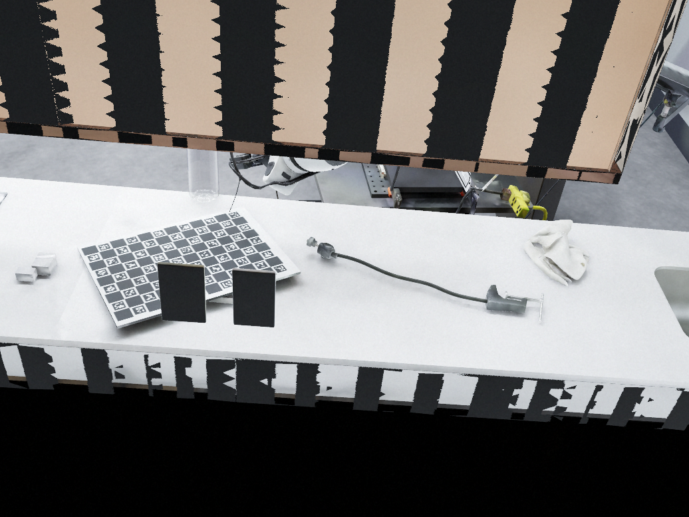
Need depth of the black gooseneck clamp near (x=328, y=251) from the camera. Report lengths in cm. Leave out the unit.
=> 156
Need depth of the small block near (x=47, y=259) from the camera. Report lengths in cm. Leave out the unit.
=> 147
Need depth of the crumpled white cloth near (x=564, y=260) from the camera. Report lengths in cm. Leave out the unit.
=> 161
